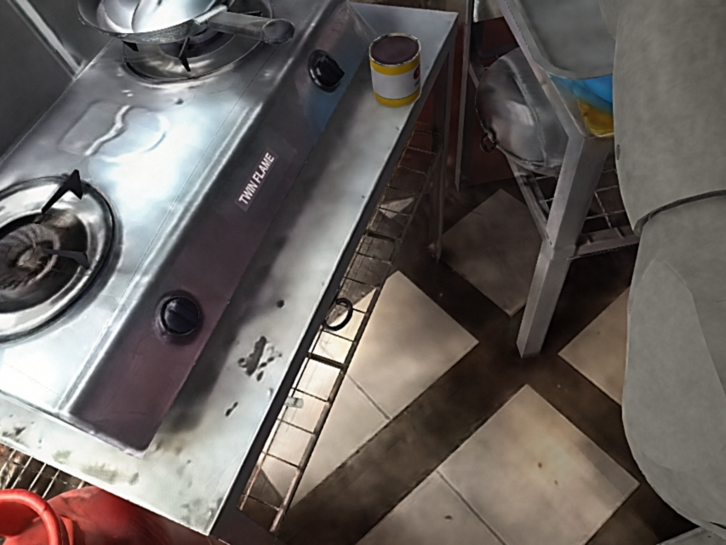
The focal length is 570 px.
Between the steel pan located at (276, 31) and the steel pot located at (536, 169), the one lying at greater depth is the steel pot.
The distance between the lens and the spot at pixel (25, 204) is 699 millimeters.
From the viewpoint of this photo, the spot at pixel (625, 31) is 381 millimeters away.
Of the two, the spot at pixel (164, 182) and the spot at pixel (106, 503), the one nearest the camera is the spot at pixel (164, 182).
